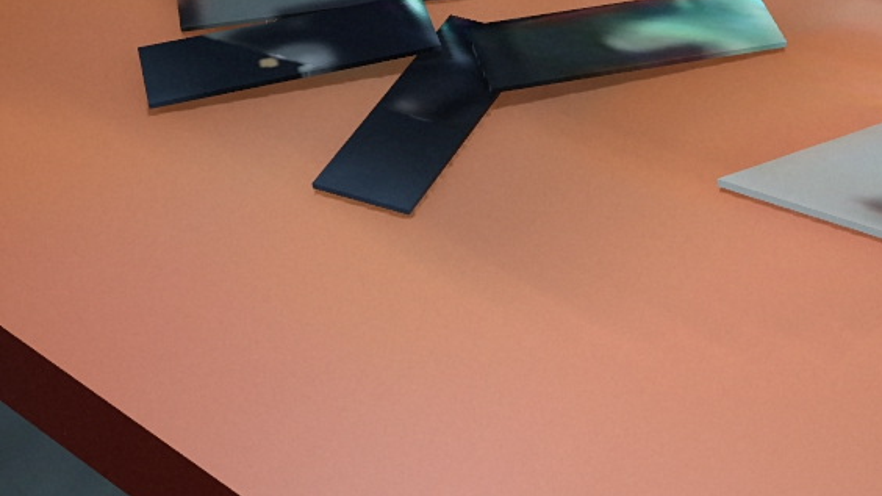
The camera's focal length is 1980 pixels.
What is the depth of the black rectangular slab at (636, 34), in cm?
42.8
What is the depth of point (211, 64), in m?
0.41
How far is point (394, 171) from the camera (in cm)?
38.5
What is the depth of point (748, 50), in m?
0.41
